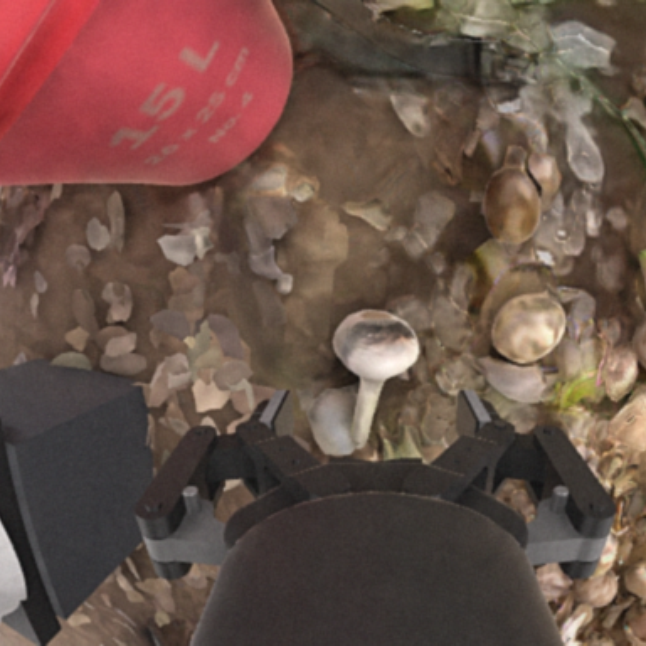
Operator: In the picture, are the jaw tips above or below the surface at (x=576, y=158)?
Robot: In the picture, the jaw tips are below the surface at (x=576, y=158).
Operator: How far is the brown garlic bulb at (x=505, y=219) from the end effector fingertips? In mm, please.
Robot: 129 mm away.
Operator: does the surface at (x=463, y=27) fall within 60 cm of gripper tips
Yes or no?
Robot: yes
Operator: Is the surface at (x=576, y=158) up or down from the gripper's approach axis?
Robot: Shift up.
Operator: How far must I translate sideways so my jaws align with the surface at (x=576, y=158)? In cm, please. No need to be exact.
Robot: From here, 14 cm to the right.
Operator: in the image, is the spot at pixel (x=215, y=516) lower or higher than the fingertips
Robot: The spot at pixel (x=215, y=516) is lower in the image.
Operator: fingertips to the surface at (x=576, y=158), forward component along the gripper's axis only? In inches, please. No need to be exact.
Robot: 4 in or so.
